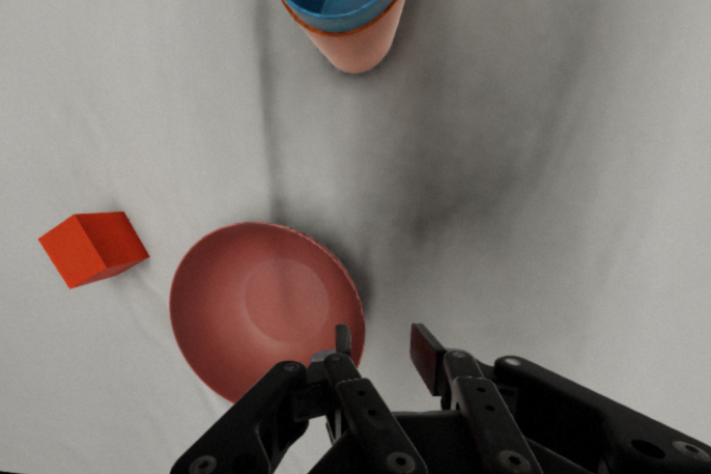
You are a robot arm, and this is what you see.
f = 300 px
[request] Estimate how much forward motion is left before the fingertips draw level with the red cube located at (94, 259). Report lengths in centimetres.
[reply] 11.2 cm or so.
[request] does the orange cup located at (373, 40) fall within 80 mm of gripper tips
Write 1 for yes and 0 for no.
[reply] 0
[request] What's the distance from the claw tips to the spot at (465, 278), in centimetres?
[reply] 13.8 cm.
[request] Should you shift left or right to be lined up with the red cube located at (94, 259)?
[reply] My answer: left.
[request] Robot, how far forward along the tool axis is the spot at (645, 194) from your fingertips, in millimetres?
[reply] 76 mm forward.
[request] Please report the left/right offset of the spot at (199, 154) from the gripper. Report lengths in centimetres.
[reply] Something like 15.3 cm left.
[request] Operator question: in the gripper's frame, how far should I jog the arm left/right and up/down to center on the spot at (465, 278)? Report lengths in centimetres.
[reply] Move the gripper 9.4 cm right and 1.1 cm up.
